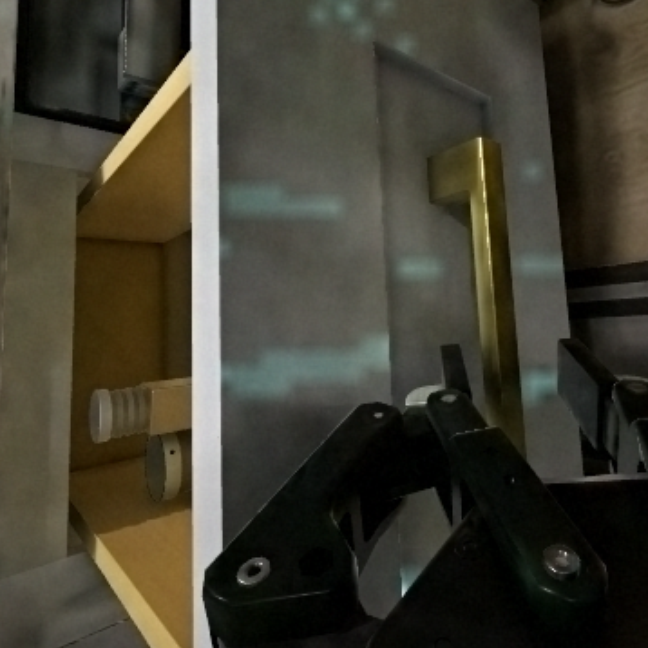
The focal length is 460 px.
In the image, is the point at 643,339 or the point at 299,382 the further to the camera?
the point at 643,339

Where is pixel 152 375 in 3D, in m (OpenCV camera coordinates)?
(-0.189, 0.053, 0.613)

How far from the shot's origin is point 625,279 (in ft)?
2.496

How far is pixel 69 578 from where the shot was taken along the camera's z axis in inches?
16.18

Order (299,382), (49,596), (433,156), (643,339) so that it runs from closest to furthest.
(299,382), (433,156), (49,596), (643,339)

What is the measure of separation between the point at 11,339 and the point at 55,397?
52 mm

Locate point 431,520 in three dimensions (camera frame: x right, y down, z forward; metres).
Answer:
(0.041, 0.068, 0.166)

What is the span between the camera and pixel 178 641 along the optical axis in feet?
0.789

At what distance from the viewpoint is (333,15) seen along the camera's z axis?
142mm

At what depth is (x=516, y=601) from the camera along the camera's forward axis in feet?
0.221

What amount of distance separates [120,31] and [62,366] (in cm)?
28.3

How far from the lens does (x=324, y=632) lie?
77mm

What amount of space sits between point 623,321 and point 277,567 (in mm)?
902

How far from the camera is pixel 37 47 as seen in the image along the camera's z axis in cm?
38.1

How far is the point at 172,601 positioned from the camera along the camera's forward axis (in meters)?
0.275

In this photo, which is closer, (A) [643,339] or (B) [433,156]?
(B) [433,156]

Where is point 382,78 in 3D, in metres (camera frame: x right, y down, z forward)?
(0.024, -0.093, 0.160)

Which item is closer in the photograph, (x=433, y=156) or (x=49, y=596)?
(x=433, y=156)

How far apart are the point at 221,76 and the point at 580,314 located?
0.909 meters

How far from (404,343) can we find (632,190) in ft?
2.773

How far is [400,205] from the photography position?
0.536 ft

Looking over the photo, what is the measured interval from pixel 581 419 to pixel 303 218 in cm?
10.6

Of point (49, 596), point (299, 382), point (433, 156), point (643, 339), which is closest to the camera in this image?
point (299, 382)
